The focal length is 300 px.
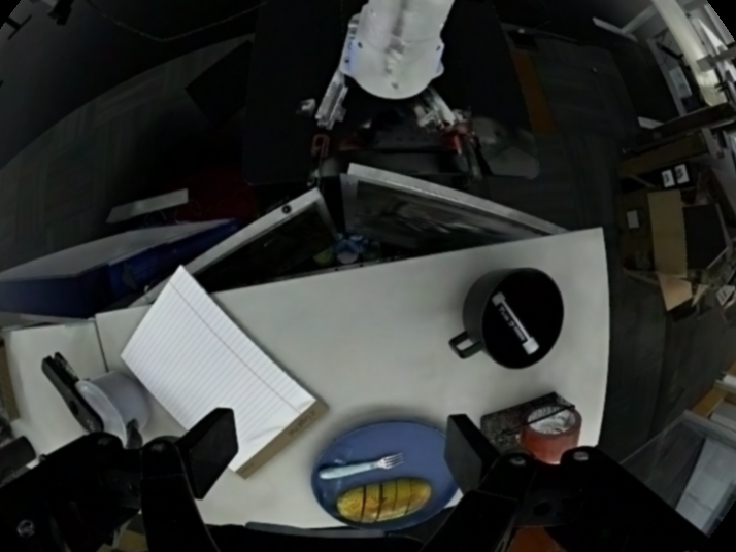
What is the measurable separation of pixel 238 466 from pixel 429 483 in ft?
1.05

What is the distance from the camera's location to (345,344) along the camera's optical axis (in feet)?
1.32

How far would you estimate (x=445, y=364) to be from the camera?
1.358ft

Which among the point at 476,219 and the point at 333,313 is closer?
the point at 333,313

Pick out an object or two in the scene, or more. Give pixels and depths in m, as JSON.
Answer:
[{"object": "white notepad", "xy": [192, 328], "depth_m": 0.383}, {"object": "framed panel", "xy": [245, 249], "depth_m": 0.586}]

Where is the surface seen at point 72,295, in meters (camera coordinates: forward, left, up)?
(0.401, 0.599, -0.042)

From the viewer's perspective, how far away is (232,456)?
97 mm

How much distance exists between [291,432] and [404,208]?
471mm

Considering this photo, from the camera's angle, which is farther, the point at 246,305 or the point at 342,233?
the point at 342,233

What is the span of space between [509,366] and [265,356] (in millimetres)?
322

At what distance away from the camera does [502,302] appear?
370 mm

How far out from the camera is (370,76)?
0.41m

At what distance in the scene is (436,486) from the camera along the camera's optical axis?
0.42 meters

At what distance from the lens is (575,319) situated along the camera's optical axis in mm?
426

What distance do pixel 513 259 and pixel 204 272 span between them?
57.6 cm

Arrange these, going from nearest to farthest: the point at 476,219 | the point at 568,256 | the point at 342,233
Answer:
the point at 568,256 → the point at 476,219 → the point at 342,233

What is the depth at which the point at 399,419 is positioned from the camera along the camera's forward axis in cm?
40.3

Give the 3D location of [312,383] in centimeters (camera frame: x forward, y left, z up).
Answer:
(40.4, 7.8, -15.3)
